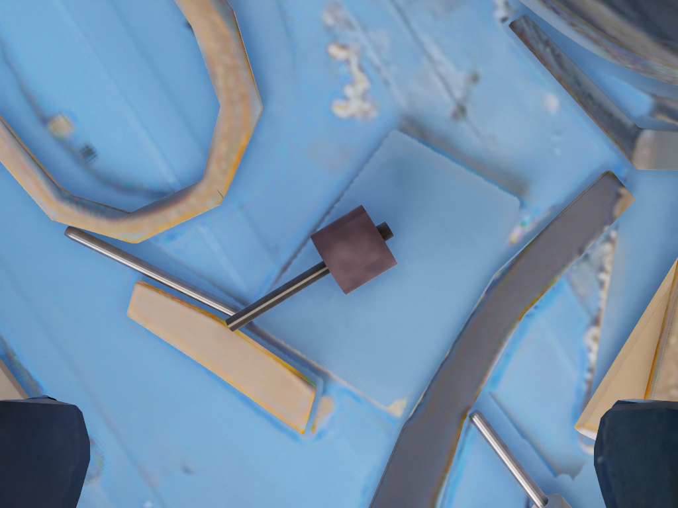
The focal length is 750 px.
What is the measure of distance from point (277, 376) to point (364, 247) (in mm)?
37

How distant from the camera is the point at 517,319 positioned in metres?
0.17

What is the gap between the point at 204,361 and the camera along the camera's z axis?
169 millimetres

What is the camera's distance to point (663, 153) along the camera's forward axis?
0.551 feet

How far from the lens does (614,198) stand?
0.549 feet

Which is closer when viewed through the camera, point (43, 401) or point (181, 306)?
point (43, 401)

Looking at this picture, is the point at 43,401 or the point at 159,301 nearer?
the point at 43,401

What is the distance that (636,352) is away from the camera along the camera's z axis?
0.17m

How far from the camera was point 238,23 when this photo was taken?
16.8 cm

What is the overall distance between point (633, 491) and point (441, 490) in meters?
0.08

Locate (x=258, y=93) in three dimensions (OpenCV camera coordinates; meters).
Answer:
(-0.018, -0.036, 0.168)

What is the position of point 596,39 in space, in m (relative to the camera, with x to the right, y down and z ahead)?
(0.054, -0.045, 0.157)

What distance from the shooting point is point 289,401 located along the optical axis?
17.0 centimetres

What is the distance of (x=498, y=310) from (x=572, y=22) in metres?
0.06

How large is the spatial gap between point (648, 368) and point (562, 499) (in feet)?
0.12

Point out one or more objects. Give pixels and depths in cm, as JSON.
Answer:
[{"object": "dark grey angular offcut", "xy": [621, 130], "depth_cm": 16.8}, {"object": "tan square", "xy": [633, 374], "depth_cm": 16.6}, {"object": "small tan strip", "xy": [188, 323], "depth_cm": 16.9}]

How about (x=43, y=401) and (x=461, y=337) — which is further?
(x=461, y=337)

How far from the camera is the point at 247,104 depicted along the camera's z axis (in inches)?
6.58
